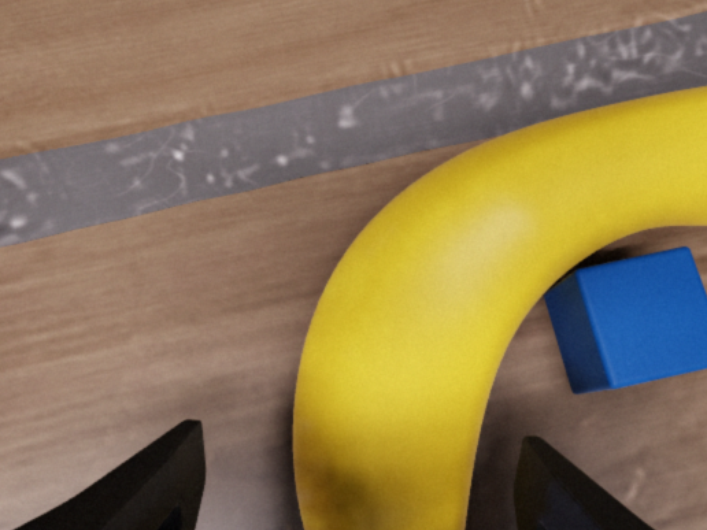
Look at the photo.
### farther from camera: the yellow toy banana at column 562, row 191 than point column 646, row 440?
No.

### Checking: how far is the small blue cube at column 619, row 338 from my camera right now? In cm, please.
12.3 centimeters.

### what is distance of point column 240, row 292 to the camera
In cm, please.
15.4 centimeters.

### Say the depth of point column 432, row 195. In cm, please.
12.7 centimeters.

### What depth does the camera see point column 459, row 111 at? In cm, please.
16.5 centimeters.

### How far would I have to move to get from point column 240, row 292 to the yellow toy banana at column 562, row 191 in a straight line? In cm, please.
8.0 centimeters.

